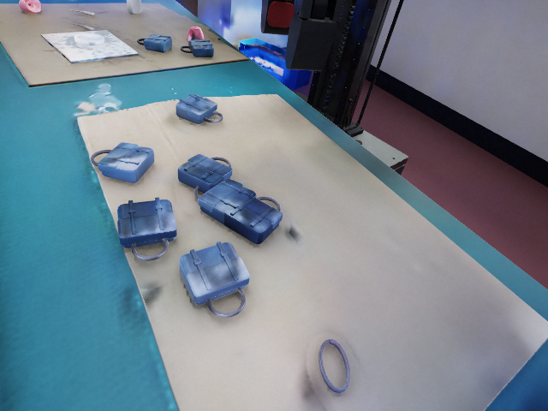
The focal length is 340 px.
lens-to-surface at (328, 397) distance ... 20.0 centimeters.
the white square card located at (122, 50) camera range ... 53.9 centimeters.
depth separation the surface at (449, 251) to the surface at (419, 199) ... 6.0 centimeters.
